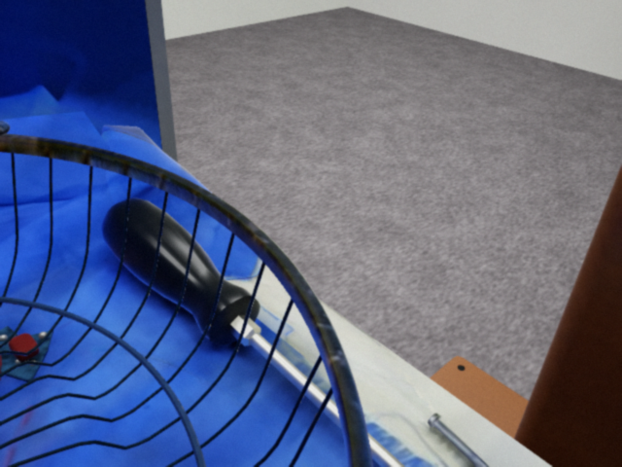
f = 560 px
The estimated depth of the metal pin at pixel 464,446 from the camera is 0.22 m.
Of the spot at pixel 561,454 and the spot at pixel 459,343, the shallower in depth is the spot at pixel 561,454.
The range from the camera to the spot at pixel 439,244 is 1.65 m.
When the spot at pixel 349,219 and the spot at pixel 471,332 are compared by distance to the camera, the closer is the spot at pixel 471,332.
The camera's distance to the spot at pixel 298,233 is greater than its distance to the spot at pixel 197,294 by 1.40 m.
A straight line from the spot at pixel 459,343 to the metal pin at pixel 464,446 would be 1.14 m long.
